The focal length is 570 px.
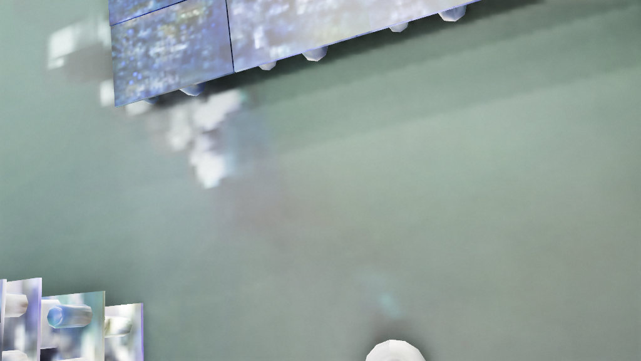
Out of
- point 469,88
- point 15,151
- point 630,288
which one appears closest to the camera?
point 630,288

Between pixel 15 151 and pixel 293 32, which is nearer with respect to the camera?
pixel 293 32

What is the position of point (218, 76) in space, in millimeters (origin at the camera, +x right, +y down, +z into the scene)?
(-29, -30, 163)

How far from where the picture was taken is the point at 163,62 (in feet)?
0.560

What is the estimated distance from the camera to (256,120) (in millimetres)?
172

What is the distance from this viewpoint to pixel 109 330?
162 millimetres

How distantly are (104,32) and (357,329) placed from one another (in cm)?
13.2

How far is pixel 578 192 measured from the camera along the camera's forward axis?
138 millimetres

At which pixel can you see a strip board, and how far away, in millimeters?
(150, 44), 174 millimeters

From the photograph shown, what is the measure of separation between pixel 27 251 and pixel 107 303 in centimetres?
3.8

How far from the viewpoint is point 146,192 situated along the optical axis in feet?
0.589

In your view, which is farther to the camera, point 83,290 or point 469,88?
point 83,290

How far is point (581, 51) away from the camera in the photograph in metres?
0.145

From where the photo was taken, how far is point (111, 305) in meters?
0.175

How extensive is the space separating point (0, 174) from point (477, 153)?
0.530 ft

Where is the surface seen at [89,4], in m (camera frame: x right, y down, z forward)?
(-0.082, -0.062, 0.203)

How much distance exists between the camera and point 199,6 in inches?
6.71

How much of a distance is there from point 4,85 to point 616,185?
0.203 meters
